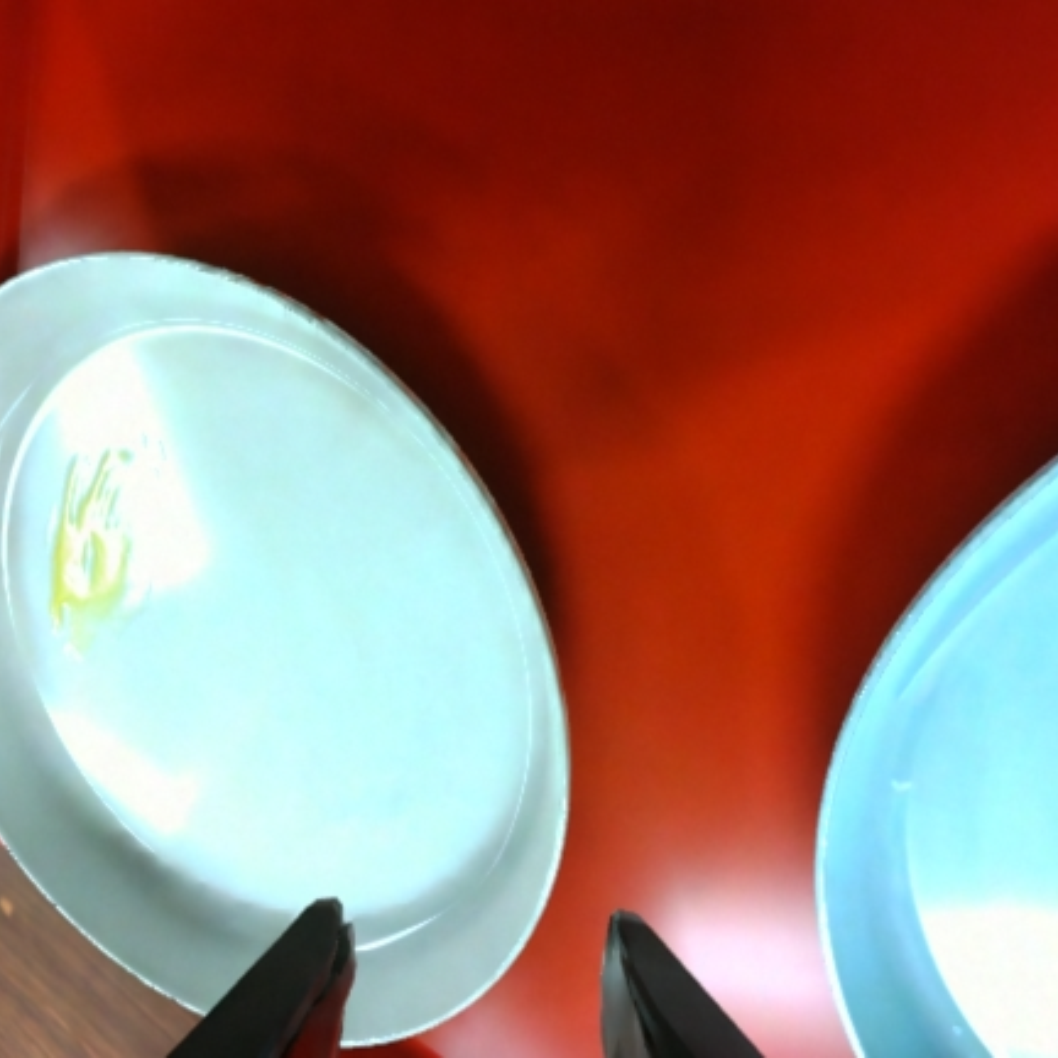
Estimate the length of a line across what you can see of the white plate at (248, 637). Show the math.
Physical size: about 18.5 cm
Edge pixels: (41, 265), (424, 1030)
Size in pixels = sqrt((424 - 41)^2 + (1030 - 265)^2) = 856 px
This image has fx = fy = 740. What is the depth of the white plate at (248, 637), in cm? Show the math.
Distance from the camera = focal length * physical size / size in pixels = 740 * 18.5 / 856 = 16.0 cm
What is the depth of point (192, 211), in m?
0.158
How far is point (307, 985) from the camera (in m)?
0.069
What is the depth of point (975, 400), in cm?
11.1
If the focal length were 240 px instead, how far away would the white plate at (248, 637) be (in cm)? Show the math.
Distance from the camera = focal length * physical size / size in pixels = 240 * 18.5 / 856 = 5.2 cm
